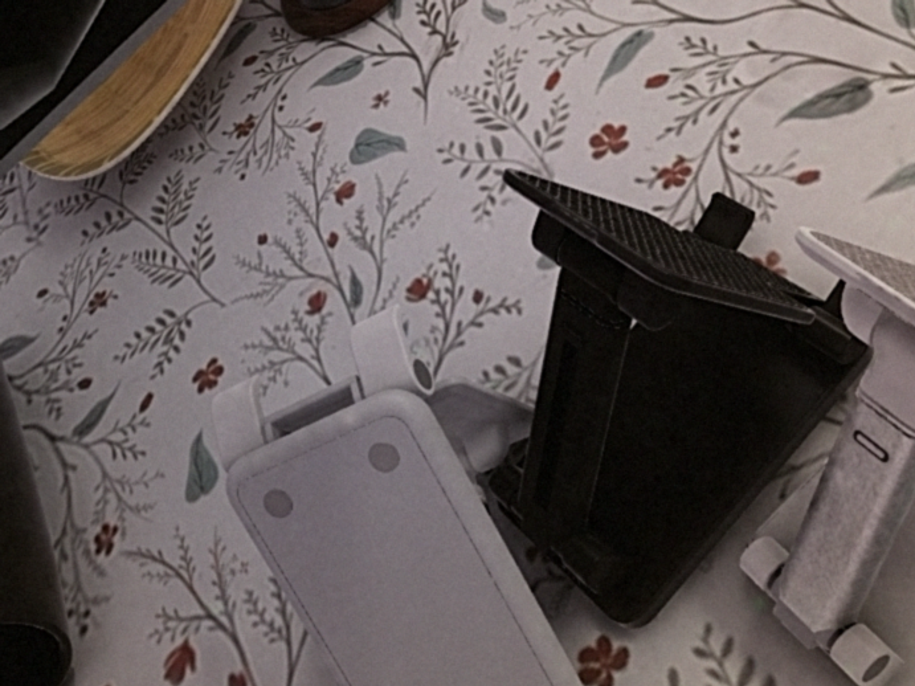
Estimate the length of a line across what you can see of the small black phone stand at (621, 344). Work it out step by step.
Physical span ≈ 12.1 cm
Opposite edges: (494, 495), (740, 203)
Span in pixels = √((740 − 494)² + (495 − 203)²) = 382 px
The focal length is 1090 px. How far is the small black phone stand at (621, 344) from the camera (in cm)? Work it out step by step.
Depth = focal length × physical span ÷ span in pixels = 1090 × 12.1 ÷ 382 = 34.5 cm
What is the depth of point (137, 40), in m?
0.081
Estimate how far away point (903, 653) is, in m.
0.277
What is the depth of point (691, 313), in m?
0.353
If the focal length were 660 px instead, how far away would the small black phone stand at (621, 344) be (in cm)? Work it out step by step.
Depth = focal length × physical span ÷ span in pixels = 660 × 12.1 ÷ 382 = 20.9 cm
